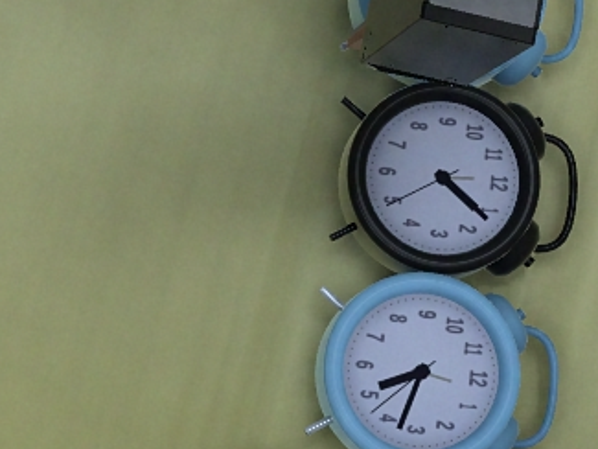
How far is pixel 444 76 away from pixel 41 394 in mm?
248

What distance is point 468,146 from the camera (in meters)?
0.99

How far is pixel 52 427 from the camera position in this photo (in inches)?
38.49

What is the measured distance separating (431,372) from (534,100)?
0.14 meters

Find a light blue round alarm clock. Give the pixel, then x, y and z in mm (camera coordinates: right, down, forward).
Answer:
[444,361], at (64, 60, 973)

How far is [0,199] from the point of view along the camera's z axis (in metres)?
0.99

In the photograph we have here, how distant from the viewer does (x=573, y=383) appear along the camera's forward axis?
1011 millimetres

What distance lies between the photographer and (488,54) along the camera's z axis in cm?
81.5

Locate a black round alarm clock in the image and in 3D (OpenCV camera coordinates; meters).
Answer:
[407,194], at (0.048, -0.014, 0.981)

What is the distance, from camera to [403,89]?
3.222 ft

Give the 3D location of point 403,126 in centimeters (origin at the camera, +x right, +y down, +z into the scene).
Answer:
(4.7, -4.4, 98.5)

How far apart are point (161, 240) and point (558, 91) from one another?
20.0 centimetres

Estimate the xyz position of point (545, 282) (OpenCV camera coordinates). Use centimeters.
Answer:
(11.3, 2.7, 101.6)

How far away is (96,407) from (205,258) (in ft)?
0.27

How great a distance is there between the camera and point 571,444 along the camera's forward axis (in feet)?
3.30

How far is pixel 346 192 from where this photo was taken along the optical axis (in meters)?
0.98
